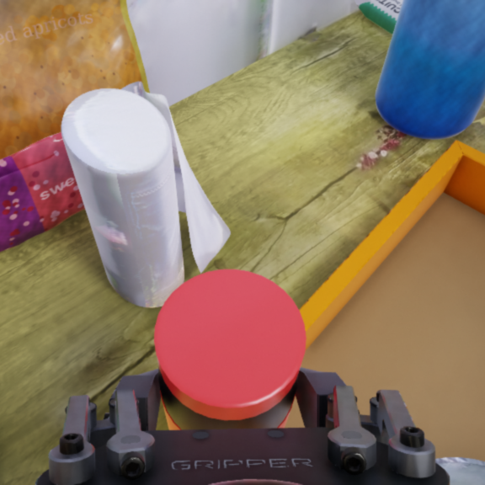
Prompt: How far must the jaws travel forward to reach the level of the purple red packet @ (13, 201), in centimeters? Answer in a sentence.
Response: To be level with the purple red packet @ (13, 201), the gripper must still advance 17.6cm.

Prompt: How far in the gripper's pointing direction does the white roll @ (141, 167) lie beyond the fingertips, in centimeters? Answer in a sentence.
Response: For the fingertips to be even with the white roll @ (141, 167), the arm must advance 6.3cm.

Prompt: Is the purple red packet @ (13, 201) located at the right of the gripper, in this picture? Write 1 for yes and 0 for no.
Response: 0

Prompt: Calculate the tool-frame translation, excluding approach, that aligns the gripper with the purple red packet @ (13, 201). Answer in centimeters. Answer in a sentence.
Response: The sideways and vertical offset from the gripper's axis to the purple red packet @ (13, 201) is 16.0cm left and 7.9cm up.

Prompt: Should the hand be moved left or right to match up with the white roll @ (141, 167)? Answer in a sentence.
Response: To bring the tool in line with the white roll @ (141, 167), nudge it left.

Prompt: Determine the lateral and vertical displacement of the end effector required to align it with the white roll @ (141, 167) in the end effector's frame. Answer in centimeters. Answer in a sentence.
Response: Aligning the claw with the white roll @ (141, 167) in the gripper frame takes 4.6cm left and 9.6cm up.

